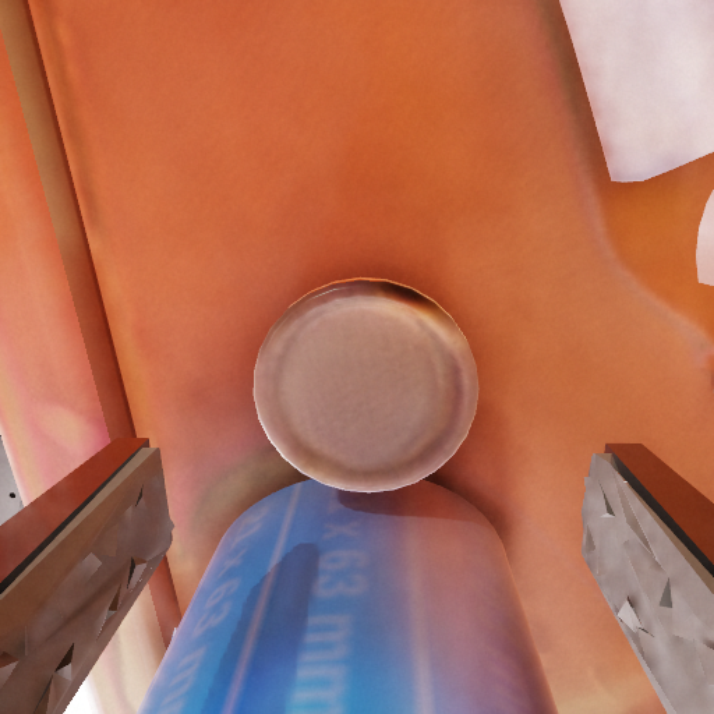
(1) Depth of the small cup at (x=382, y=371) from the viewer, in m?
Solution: approximately 0.094 metres
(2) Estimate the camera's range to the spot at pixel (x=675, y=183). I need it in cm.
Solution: approximately 10.6 centimetres
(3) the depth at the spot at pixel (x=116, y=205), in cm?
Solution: approximately 11.3 centimetres
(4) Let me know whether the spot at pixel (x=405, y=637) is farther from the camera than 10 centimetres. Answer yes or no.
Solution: no
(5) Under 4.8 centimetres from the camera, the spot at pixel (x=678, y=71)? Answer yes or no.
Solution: no
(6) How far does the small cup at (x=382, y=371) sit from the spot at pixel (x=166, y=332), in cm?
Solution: approximately 5.6 centimetres
